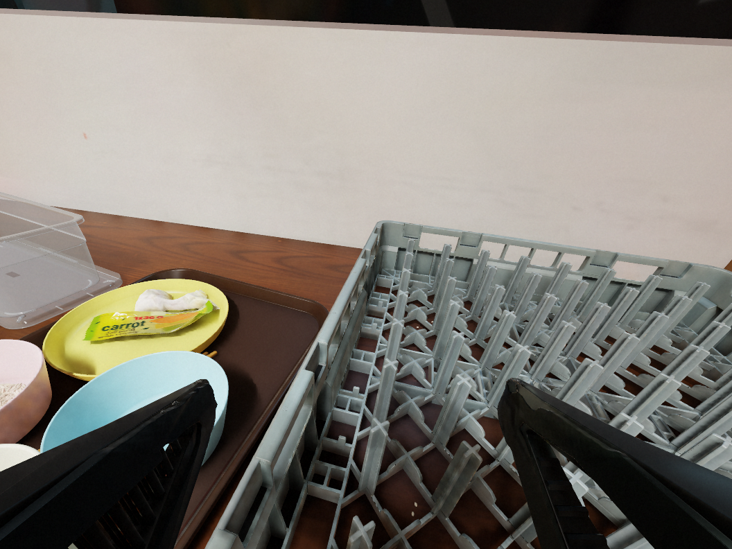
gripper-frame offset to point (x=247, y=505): left by 51 millimetres, down by 80 millimetres, forward by 9 millimetres
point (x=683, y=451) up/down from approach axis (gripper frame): down by 154 millimetres
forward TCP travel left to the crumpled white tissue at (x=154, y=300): 259 millimetres
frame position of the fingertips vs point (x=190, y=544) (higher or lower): higher
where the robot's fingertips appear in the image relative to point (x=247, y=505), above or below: above
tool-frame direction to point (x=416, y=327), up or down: down
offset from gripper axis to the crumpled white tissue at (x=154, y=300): left by 259 millimetres, down by 91 millimetres
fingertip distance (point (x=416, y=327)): 324 millimetres
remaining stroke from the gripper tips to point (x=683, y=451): 101 millimetres
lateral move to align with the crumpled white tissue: left by 259 millimetres
